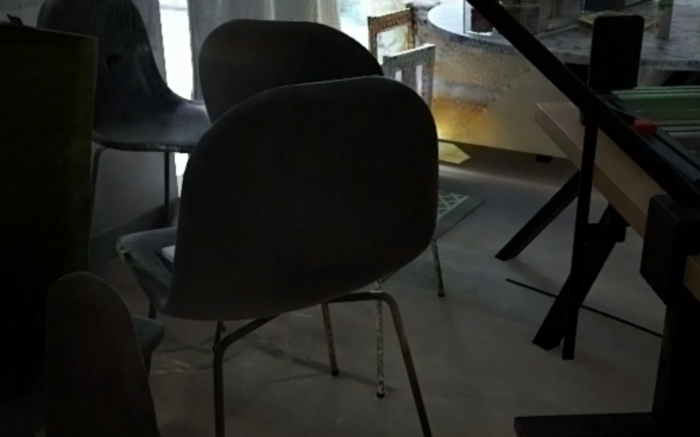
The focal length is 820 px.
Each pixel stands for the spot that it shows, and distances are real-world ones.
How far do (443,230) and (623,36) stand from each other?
4.858 feet

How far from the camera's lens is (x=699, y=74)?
5.987 feet

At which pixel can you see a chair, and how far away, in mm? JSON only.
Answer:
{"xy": [350, 151], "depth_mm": 1135}

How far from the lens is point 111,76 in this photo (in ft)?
7.329

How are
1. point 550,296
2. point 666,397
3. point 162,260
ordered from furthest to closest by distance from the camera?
1. point 550,296
2. point 666,397
3. point 162,260

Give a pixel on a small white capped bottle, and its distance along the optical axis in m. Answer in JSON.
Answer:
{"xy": [667, 5], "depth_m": 1.637}

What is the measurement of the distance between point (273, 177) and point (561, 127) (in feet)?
1.426

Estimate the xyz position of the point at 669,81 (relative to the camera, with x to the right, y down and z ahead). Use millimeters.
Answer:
(716, -308, 1848)

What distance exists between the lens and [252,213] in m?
1.111

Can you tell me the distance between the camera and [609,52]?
1.193 metres

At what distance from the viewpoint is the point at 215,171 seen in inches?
42.15

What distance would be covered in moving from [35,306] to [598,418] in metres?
1.053

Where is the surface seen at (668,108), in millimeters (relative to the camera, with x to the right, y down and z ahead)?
(474, -164, 1227)

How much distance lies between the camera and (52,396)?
0.908 m

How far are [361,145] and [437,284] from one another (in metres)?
1.137

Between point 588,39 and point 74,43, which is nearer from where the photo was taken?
point 74,43

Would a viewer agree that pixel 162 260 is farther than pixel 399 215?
Yes

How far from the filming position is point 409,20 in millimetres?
3116

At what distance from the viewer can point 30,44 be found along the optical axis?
864mm
